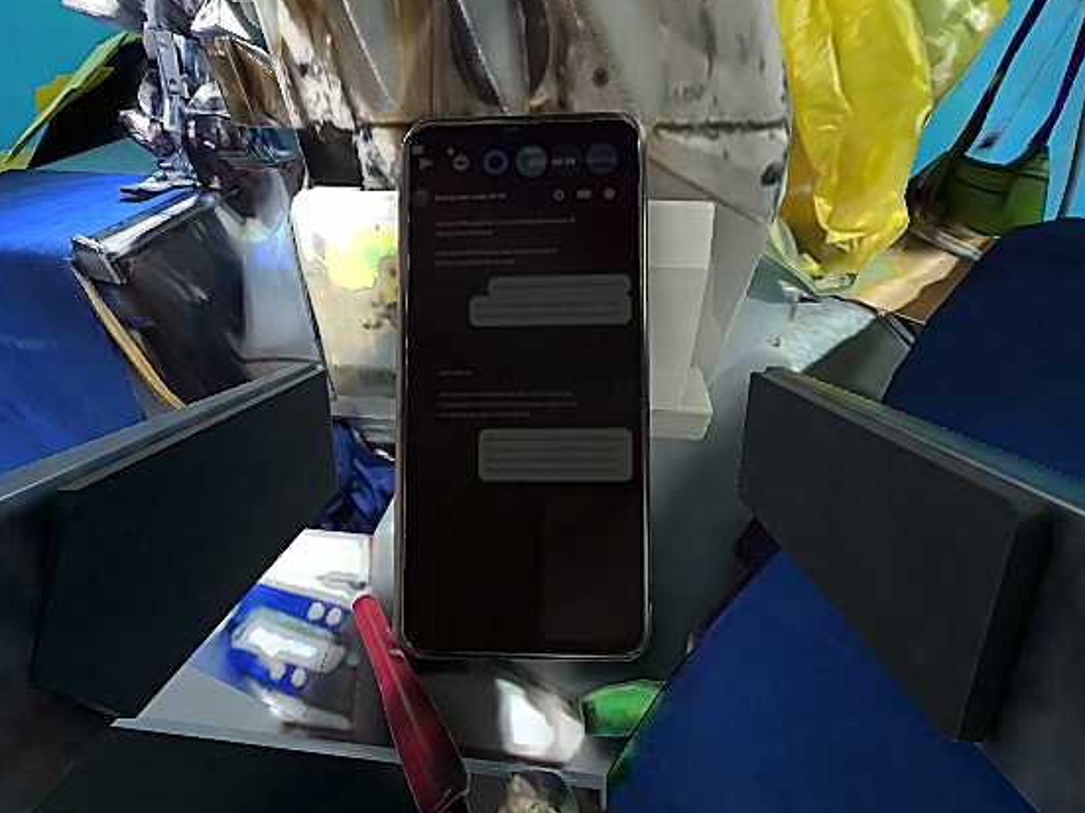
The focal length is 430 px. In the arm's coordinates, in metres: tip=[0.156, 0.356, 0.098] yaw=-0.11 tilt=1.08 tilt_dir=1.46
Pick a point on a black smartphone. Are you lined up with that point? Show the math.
Black smartphone: at (554, 315)
Where the gripper would land if it went straight down: (537, 544)
Error right in the picture ≈ 0.005 m
Error up in the picture ≈ 0.047 m
Picture right, in the arm's axes = (cos(yaw), sin(yaw)) = (cos(-0.11), sin(-0.11)) = (0.994, -0.110)
Picture up, in the arm's axes = (-sin(yaw), cos(yaw)) = (0.110, 0.994)
Move = error right × picture right + error up × picture up = 0.005 × (0.994, -0.110) + 0.047 × (0.110, 0.994) = (0.010, 0.046) m
New position = tip + move = (0.156, 0.356) + (0.010, 0.046) = (0.166, 0.402) m
Distance to move = √(0.010² + 0.046²) = 0.047 m
Lined up (within 0.02 m)? 0.047 ≥ 0.02, so no
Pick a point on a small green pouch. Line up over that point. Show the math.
Small green pouch: at (973, 209)
Where the gripper would land if it went straight down: (537, 544)
Error right in the picture ≈ 0.333 m
Error up in the picture ≈ 0.274 m
Picture right, in the arm's axes = (cos(yaw), sin(yaw)) = (cos(-0.11), sin(-0.11)) = (0.994, -0.110)
Picture up, in the arm's axes = (-sin(yaw), cos(yaw)) = (0.110, 0.994)
Move = error right × picture right + error up × picture up = 0.333 × (0.994, -0.110) + 0.274 × (0.110, 0.994) = (0.361, 0.236) m
New position = tip + move = (0.156, 0.356) + (0.361, 0.236) = (0.517, 0.592) m
Distance to move = √(0.361² + 0.236²) = 0.431 m
Lined up before moving (within 0.02 m)? 0.431 ≥ 0.02, so no
